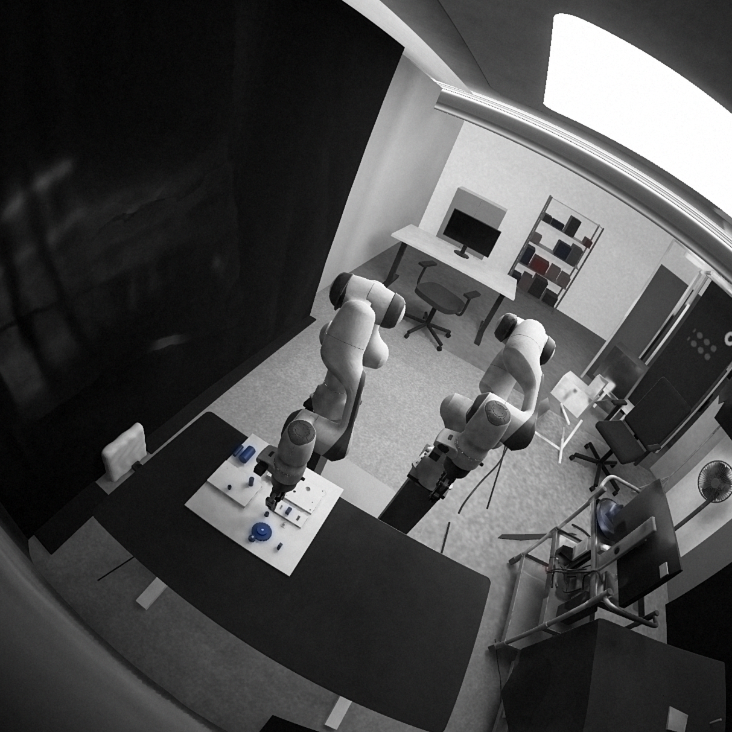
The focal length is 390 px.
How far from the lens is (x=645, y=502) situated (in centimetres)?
139.2

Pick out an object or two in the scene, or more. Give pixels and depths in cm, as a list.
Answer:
- cart [533,581]: 204.2 cm
- monitor [635,548]: 128.3 cm
- white rounded block [122,460]: 179.6 cm

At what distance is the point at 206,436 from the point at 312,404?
17.80 inches

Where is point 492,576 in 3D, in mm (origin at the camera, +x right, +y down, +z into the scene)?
(805, 1335, 2163)

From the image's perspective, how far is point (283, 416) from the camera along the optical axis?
263.8 centimetres

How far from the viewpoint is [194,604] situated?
848 mm

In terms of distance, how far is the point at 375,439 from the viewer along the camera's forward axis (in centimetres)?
277.5

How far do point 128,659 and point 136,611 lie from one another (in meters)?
0.253

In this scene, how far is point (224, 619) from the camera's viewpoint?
2.788 feet

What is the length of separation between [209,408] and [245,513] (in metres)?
1.505

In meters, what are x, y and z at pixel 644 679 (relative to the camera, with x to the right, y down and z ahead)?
(1.210, 1.365, 1.006)

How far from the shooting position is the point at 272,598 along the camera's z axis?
0.946 metres

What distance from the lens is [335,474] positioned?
206.4cm

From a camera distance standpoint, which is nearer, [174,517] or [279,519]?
[174,517]

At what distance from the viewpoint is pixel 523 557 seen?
2.130 metres

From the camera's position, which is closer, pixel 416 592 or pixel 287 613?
pixel 287 613

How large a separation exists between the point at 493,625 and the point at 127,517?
6.710 ft

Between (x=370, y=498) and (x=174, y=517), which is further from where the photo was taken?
(x=370, y=498)
